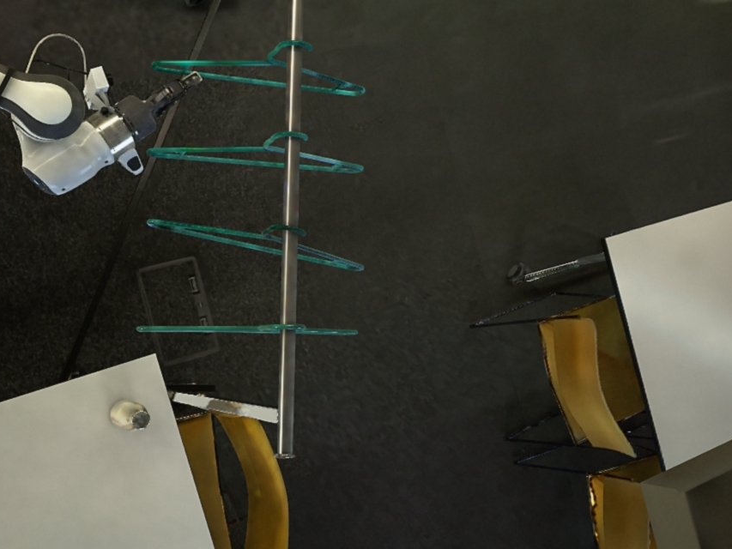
Looking through the camera, the green hanger at x=299, y=43 is about 1.42 m away.
Ranking point x=0, y=65 and point x=153, y=365 by depth, the farther comes out as point x=153, y=365.
Out of the metal clothes rack at x=288, y=351 and point x=141, y=401, the one further from the camera is point x=141, y=401.
In this photo, of point x=27, y=546 and point x=296, y=220, the more distant one is point x=27, y=546.
